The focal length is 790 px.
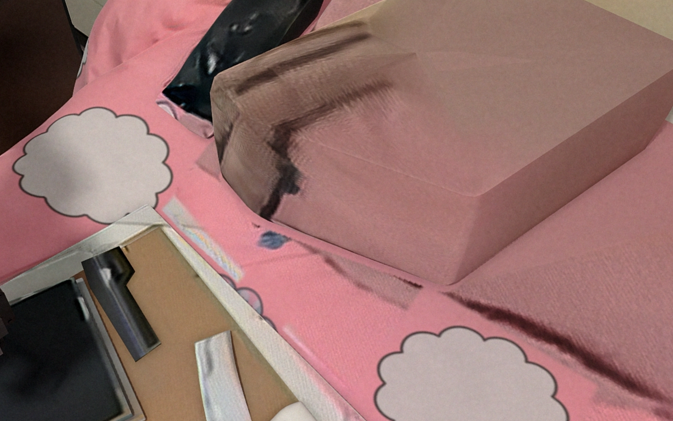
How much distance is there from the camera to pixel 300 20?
113.7cm

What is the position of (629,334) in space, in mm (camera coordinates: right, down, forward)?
(352, 149, 956)

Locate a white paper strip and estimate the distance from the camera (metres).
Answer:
[215,360], 0.913 metres

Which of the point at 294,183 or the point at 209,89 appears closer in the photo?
the point at 294,183

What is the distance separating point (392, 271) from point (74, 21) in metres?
1.045

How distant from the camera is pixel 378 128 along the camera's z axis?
33.53 inches

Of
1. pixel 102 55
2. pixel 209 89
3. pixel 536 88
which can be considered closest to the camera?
pixel 536 88

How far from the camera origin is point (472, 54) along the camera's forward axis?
909 mm

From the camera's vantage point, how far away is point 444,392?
36.35 inches

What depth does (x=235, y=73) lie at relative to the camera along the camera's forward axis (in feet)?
2.941

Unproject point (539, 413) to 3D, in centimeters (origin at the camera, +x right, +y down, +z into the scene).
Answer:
(23.2, 23.2, 90.7)

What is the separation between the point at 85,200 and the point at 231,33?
0.309 metres

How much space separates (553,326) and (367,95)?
0.361 m

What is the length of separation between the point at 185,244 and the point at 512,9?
0.498 m

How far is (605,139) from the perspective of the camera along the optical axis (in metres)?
0.942

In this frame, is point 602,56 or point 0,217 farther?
point 0,217

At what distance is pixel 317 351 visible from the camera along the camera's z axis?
37.41 inches

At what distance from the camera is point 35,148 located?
1099mm
